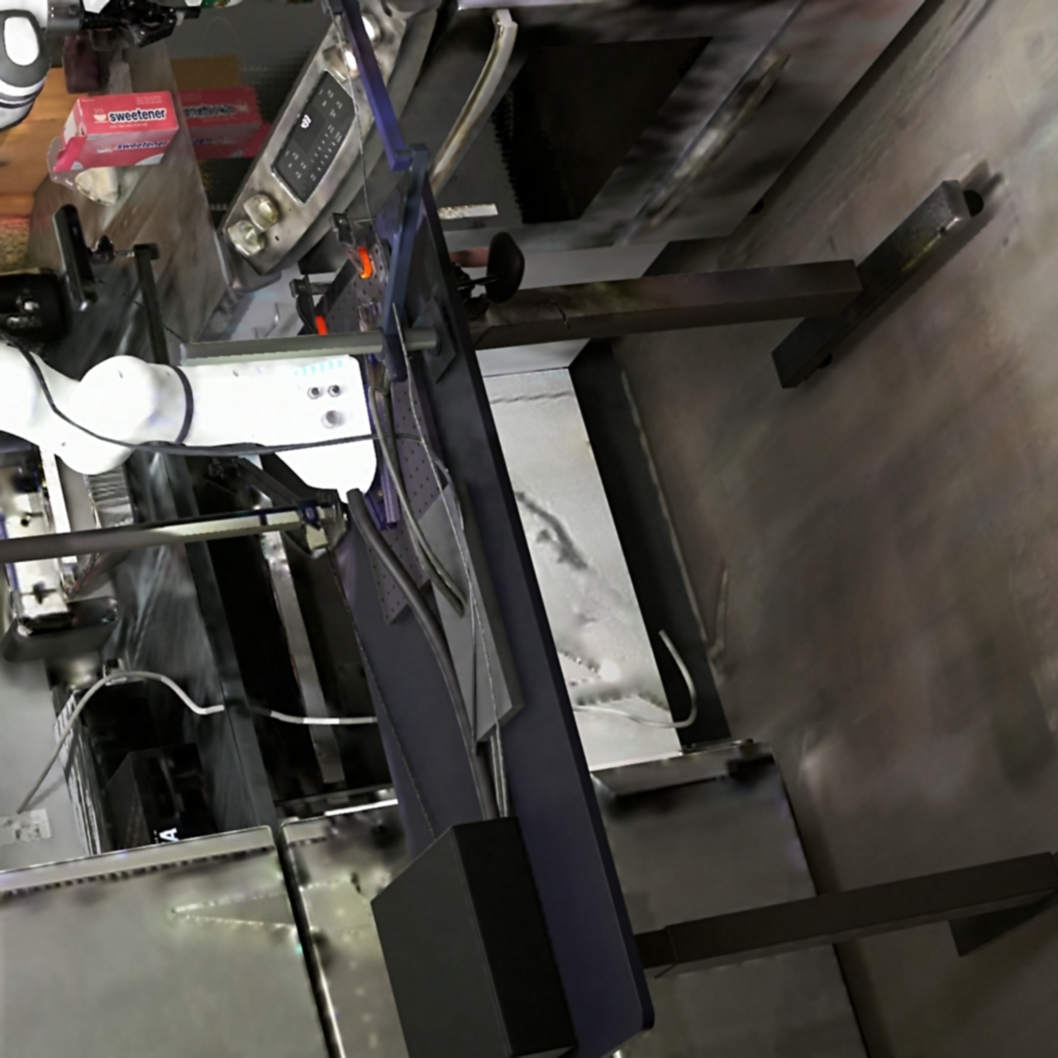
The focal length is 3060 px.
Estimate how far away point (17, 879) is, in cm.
455.0
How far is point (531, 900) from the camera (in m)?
3.94
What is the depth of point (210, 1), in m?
4.35
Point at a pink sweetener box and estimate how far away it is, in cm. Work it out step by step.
Pixel: (154, 126)
Opposite edges: (61, 134), (178, 125)
Span in pixels = √((178 - 61)² + (134 - 125)²) = 117 px
Actual span ≈ 19.4 cm
Distance = focal length · actual span / span in pixels = 3060 · 19.4 / 117 = 507.4 cm
